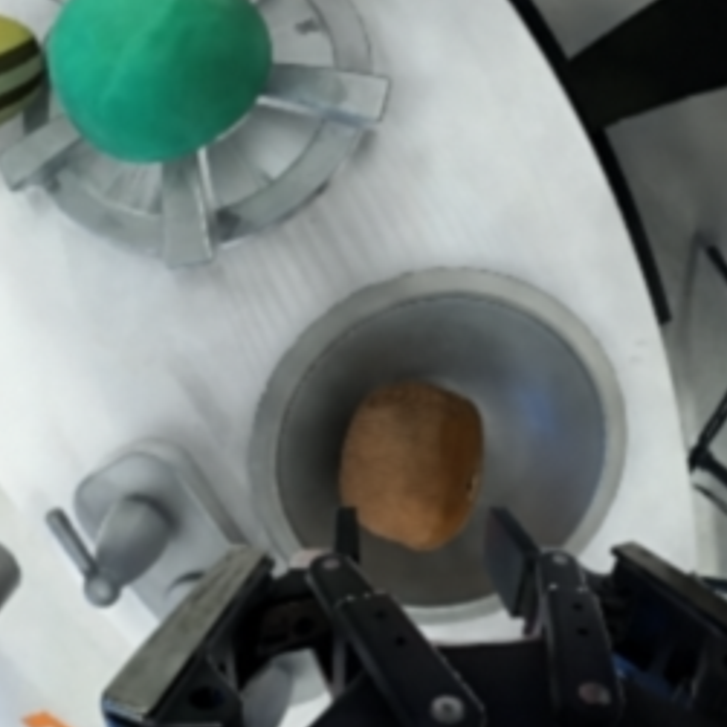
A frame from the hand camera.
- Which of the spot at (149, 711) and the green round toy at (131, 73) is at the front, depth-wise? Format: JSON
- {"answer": "spot at (149, 711)"}
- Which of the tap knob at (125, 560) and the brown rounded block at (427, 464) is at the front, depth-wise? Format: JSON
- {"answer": "tap knob"}
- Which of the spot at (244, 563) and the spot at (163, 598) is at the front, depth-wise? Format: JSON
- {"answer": "spot at (244, 563)"}
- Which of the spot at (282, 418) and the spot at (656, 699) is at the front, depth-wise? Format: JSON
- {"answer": "spot at (656, 699)"}
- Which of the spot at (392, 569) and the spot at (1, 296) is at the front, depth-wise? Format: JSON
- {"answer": "spot at (1, 296)"}
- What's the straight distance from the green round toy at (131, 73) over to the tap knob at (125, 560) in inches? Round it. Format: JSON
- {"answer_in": 6}
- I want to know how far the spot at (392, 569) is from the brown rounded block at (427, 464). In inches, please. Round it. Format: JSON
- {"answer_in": 3}
